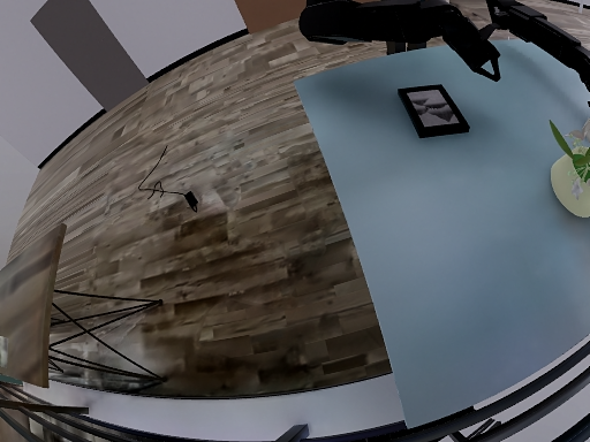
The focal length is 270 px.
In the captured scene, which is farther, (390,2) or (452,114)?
(452,114)

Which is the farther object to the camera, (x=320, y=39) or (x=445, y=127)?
(x=320, y=39)

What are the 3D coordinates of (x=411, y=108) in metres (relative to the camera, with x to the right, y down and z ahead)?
(0.242, -0.232, 0.484)

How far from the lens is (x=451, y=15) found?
291 mm

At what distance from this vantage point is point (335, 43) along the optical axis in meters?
0.555

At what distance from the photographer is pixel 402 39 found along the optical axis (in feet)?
1.260

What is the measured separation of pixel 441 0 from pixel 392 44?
0.562m

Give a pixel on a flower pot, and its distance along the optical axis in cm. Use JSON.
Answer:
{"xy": [570, 169], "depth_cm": 27.3}

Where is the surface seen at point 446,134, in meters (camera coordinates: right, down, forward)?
(0.296, -0.170, 0.447)

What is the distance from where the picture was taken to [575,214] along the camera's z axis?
0.955 feet

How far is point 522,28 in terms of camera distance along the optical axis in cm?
39.1

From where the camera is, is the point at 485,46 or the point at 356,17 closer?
the point at 485,46

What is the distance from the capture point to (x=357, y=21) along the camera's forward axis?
42.0 centimetres

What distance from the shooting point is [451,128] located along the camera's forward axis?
0.435m

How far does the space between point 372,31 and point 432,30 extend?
4.99 inches

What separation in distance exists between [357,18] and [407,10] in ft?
0.409

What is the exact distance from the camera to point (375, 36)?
423 mm

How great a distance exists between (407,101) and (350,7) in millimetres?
233
